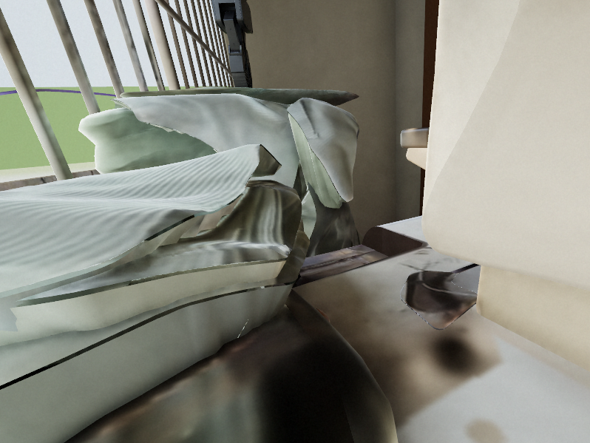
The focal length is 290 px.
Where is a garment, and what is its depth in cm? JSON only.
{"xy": [319, 145], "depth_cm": 29.5}
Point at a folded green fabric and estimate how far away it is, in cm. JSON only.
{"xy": [52, 225], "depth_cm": 5.2}
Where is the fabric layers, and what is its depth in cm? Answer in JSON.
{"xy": [50, 396], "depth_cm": 4.0}
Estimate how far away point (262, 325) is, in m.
0.07
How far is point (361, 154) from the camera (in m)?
2.17
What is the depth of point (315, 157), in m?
0.29
